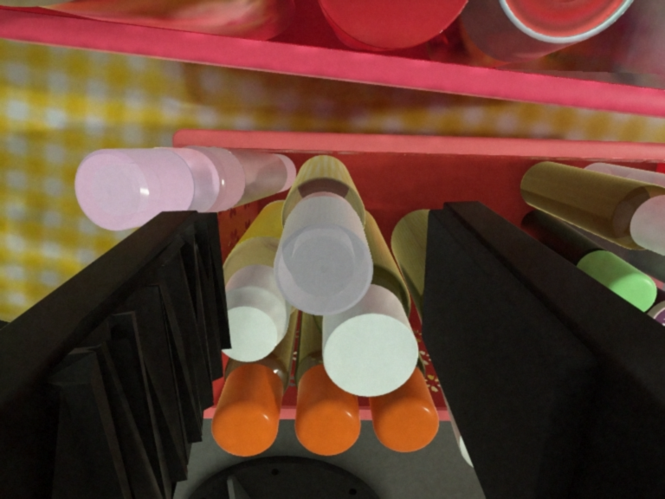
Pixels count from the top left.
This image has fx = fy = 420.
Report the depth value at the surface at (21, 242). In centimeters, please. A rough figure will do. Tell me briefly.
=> Roughly 25 cm from the viewpoint.
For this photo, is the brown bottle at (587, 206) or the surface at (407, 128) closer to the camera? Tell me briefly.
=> The brown bottle at (587, 206) is closer to the camera.
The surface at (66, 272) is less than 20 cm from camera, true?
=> no
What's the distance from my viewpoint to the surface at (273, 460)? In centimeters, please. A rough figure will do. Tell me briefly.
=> I'd estimate 44 cm.
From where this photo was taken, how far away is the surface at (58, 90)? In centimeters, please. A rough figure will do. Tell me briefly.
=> Roughly 22 cm from the viewpoint.
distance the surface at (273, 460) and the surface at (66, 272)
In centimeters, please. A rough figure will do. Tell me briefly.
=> Straight line: 30 cm.
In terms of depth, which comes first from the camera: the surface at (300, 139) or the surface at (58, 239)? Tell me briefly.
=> It looks like the surface at (300, 139) is nearer.
